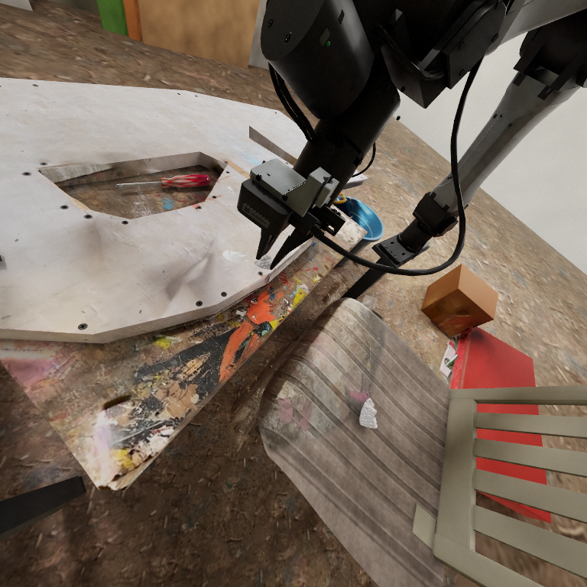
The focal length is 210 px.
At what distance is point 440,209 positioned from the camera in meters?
0.438

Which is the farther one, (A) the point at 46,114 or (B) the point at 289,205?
(A) the point at 46,114

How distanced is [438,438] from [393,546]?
0.241 m

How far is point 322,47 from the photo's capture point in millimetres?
126

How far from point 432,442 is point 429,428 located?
2.9 cm

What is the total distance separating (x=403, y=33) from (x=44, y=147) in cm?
51.4

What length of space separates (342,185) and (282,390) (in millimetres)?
340

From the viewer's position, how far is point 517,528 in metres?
0.324

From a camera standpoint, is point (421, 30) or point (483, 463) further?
point (483, 463)

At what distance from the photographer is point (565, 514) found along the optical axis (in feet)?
0.994

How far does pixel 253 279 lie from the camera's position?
334mm

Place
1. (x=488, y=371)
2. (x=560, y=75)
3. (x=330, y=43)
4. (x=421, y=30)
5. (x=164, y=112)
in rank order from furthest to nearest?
(x=488, y=371) > (x=164, y=112) > (x=560, y=75) > (x=421, y=30) > (x=330, y=43)

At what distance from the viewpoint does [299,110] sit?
0.184m

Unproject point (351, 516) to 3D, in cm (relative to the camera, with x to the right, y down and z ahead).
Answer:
(9.4, 36.3, 34.3)

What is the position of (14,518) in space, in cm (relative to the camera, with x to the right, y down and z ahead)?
(-42.4, 34.2, 32.0)

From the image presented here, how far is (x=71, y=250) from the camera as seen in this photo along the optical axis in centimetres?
26.5

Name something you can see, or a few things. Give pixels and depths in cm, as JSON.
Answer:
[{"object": "larger white scrap", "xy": [368, 419], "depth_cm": 41.9}, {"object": "chair", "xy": [416, 482], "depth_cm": 42.8}, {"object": "brown cardboard box", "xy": [458, 296], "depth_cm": 108.9}, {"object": "red handled screwdriver", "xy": [180, 182], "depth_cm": 42.1}]

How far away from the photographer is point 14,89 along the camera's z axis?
38.3 centimetres
